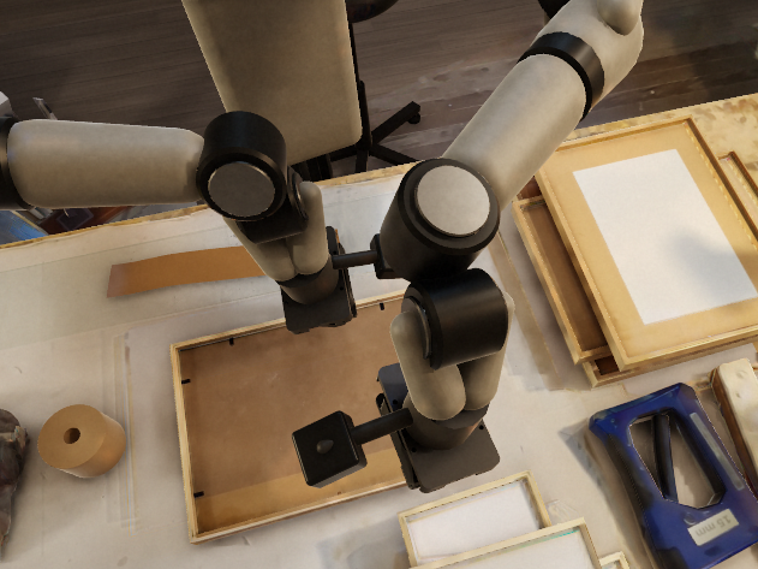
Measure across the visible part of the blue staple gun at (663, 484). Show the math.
Physical size: about 11.8 cm
Edge pixels: (629, 503), (727, 451)
Size in pixels = sqrt((727 - 629)^2 + (503 - 451)^2) = 111 px
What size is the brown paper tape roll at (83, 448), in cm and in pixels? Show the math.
Physical size: about 6.8 cm
Edge pixels: (66, 472), (97, 410)
Size in pixels = sqrt((97 - 66)^2 + (472 - 410)^2) = 69 px
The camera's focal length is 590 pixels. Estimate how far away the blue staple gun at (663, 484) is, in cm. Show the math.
Depth = focal length * physical size / size in pixels = 590 * 11.8 / 111 = 62.7 cm
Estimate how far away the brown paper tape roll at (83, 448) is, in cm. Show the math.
Depth = focal length * physical size / size in pixels = 590 * 6.8 / 69 = 58.1 cm
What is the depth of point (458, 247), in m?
0.339
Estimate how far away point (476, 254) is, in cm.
35.2
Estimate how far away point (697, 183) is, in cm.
74.7
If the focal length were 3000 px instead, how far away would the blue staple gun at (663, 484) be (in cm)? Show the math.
Depth = focal length * physical size / size in pixels = 3000 * 11.8 / 111 = 318.9 cm
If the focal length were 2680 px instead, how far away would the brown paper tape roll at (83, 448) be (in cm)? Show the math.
Depth = focal length * physical size / size in pixels = 2680 * 6.8 / 69 = 264.1 cm
